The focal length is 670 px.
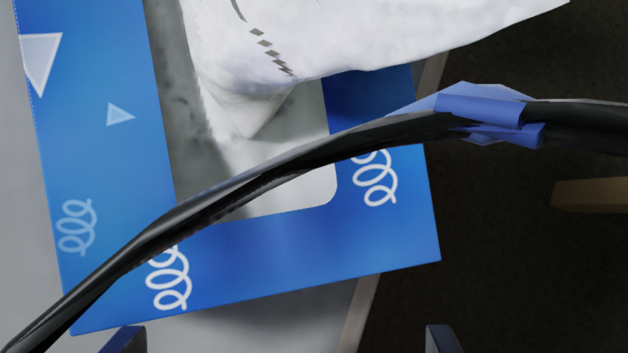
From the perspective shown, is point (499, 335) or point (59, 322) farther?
point (499, 335)

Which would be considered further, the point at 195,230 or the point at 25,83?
the point at 25,83

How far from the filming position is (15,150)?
0.926ft

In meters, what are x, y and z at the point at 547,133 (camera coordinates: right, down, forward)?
(0.031, -0.006, 0.087)

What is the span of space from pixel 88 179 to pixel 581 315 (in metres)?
1.15

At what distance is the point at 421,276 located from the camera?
3.676 feet

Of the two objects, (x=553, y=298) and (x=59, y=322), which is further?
(x=553, y=298)

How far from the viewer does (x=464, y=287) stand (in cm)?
113.7

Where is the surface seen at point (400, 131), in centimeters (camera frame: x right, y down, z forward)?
(1.2, -0.6, 9.6)

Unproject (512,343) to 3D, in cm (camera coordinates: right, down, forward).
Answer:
(34.3, 28.9, 115.2)

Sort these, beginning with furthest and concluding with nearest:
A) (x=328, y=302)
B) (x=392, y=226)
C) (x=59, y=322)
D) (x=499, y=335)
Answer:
(x=499, y=335), (x=328, y=302), (x=392, y=226), (x=59, y=322)

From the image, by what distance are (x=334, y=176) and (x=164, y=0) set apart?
8.9 cm

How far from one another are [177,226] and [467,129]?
46mm

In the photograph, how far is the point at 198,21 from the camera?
192mm

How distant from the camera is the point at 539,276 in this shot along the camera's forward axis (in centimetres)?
117.0

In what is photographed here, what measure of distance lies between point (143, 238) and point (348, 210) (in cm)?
12.0

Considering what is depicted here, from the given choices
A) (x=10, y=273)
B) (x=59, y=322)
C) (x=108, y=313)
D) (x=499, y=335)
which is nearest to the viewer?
(x=59, y=322)

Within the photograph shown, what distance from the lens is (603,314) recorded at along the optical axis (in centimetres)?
119.5

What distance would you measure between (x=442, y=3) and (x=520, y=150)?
1.08 meters

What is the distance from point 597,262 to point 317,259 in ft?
3.66

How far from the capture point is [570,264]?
1184mm

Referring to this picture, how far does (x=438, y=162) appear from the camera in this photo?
3.728ft

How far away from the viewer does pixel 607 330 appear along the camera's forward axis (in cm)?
119.5
